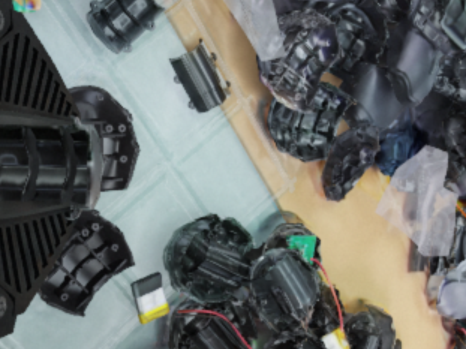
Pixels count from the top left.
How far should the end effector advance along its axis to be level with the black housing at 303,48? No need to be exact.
The black housing at 303,48 is 0.22 m ahead.
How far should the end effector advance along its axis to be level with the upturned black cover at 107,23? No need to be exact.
The upturned black cover at 107,23 is 0.16 m ahead.
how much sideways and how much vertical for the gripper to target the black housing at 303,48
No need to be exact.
It needs 0.07 m right and 0.07 m up.
